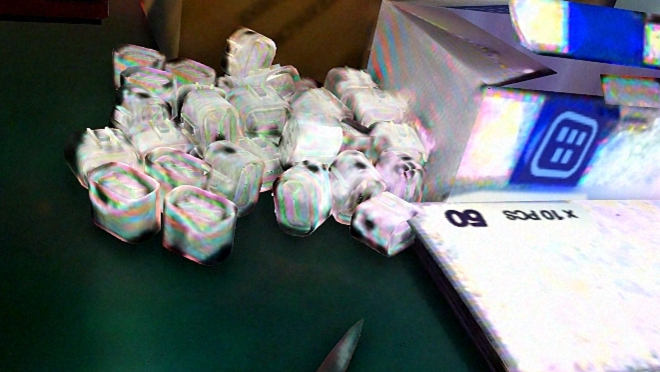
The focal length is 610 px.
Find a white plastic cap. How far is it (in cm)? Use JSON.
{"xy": [198, 215], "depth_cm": 25.0}
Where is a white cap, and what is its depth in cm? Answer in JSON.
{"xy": [386, 140], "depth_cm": 31.3}
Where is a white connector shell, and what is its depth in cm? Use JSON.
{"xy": [123, 193], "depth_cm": 25.1}
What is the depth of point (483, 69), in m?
0.29
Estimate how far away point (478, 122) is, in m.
0.28
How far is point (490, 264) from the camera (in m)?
0.27
